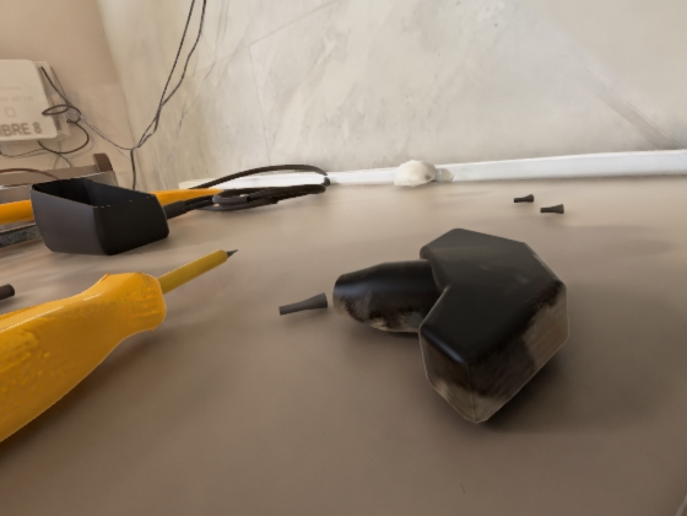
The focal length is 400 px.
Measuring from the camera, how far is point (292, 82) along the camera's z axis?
0.476 m

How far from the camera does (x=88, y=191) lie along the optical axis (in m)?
0.305

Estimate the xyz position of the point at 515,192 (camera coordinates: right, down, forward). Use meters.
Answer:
(0.107, -0.041, 0.234)

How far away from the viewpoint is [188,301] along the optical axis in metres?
0.137

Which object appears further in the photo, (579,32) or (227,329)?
(579,32)

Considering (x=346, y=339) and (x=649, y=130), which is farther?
(x=649, y=130)

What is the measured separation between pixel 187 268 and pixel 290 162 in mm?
423

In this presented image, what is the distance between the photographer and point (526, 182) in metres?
0.262

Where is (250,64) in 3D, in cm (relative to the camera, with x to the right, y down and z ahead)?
(-12.1, -25.9, 52.7)

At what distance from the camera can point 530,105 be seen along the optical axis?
288mm

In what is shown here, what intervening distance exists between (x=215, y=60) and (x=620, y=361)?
0.653 meters

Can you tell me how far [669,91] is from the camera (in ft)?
0.736

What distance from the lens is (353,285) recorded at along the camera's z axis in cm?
9.0

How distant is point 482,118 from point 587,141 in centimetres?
8.4

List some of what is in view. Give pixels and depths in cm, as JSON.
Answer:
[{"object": "black connector", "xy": [488, 288], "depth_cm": 6.7}, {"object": "small knife", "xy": [9, 237], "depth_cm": 31.7}, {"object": "black plastic casing", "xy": [77, 229], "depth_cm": 23.8}]

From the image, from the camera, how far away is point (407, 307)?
0.081 m

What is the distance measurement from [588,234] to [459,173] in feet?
0.601

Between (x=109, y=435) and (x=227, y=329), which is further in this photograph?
(x=227, y=329)
